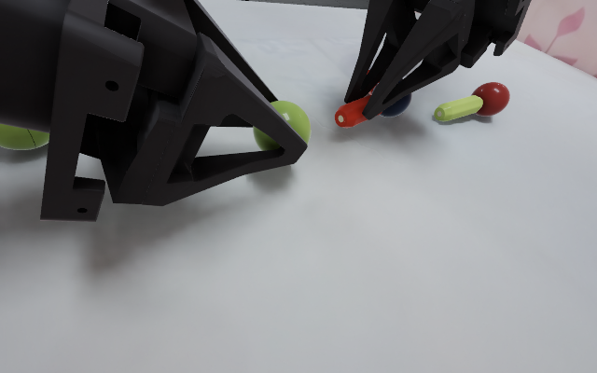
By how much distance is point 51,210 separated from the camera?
7.5cm

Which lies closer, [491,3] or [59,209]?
[59,209]

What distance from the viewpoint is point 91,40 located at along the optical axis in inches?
2.01

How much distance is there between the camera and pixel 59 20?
0.068 meters

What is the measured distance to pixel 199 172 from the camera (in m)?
0.114

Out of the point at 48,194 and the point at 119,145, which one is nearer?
the point at 48,194

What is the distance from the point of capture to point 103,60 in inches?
2.09

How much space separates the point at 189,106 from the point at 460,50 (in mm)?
190

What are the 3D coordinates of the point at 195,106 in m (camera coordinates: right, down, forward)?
(-0.032, -0.025, 0.079)

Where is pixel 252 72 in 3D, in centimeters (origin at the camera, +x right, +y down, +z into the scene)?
(-2.5, -6.2, 13.8)

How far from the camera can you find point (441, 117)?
0.829 ft

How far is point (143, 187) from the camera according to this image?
9.6cm

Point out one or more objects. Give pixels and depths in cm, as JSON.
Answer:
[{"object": "yellow-green stick", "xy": [464, 103], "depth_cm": 25.1}, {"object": "red stick", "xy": [351, 111], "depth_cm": 19.1}, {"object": "red ball", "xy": [493, 103], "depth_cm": 25.7}]

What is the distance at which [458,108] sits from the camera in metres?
0.249

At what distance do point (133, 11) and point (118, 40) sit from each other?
0.063 feet

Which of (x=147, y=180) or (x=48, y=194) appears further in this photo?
(x=147, y=180)

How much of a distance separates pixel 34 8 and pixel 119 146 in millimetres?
48
